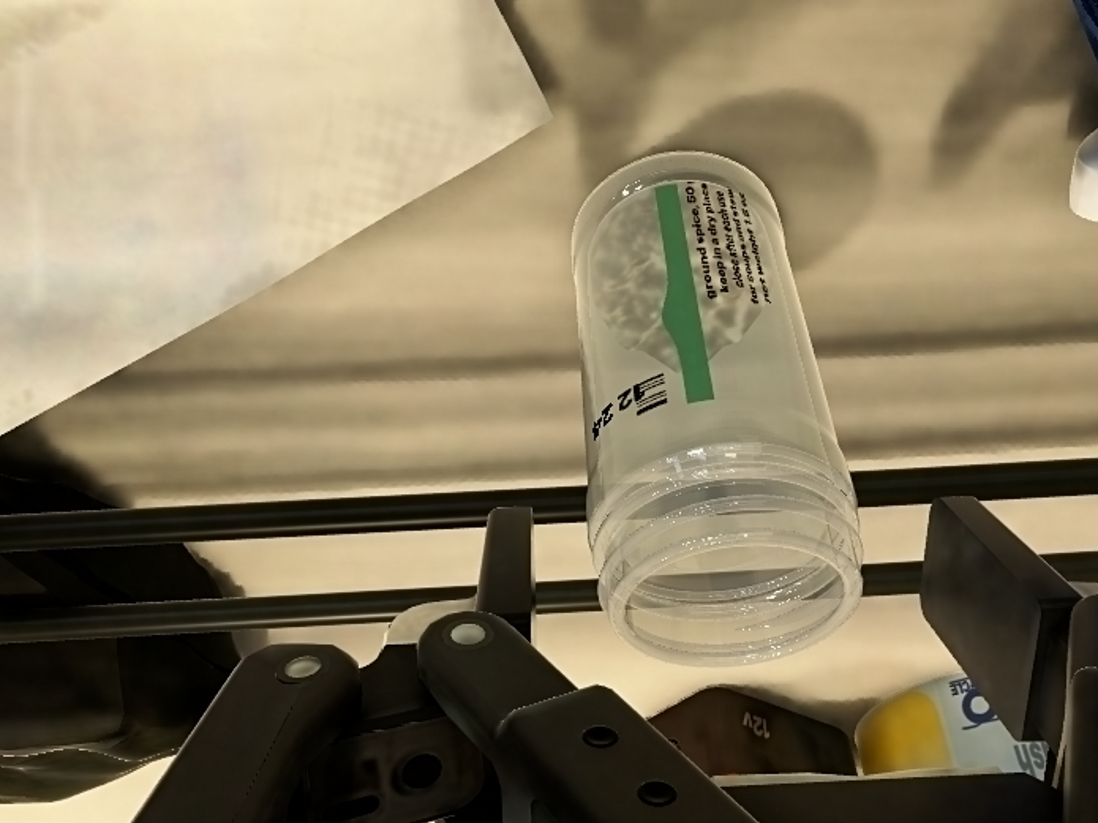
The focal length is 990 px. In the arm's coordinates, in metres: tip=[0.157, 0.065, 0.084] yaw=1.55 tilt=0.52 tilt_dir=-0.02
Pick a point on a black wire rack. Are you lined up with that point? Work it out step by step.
Black wire rack: pixel (275, 515)
Going straight down, the gripper lands at: (677, 257)
Offset right in the picture: about -0.093 m
Offset up in the picture: about -0.049 m
Picture right, in the arm's axes = (cos(yaw), sin(yaw)) = (cos(1.55), sin(1.55)) = (0.021, 1.000)
Picture up, in the arm's axes = (-sin(yaw), cos(yaw)) = (-1.000, 0.021)
Move = offset right * picture right + offset up * picture up = -0.093 * (0.021, 1.000) + (-0.049) * (-1.000, 0.021) = (0.047, -0.094) m
New position = tip + move = (0.157, 0.065) + (0.047, -0.094) = (0.204, -0.029) m
Distance to move = sqrt(0.047^2 + (-0.094)^2) = 0.105 m
Lined up (within 0.02 m)? 0.105 >= 0.02, so no
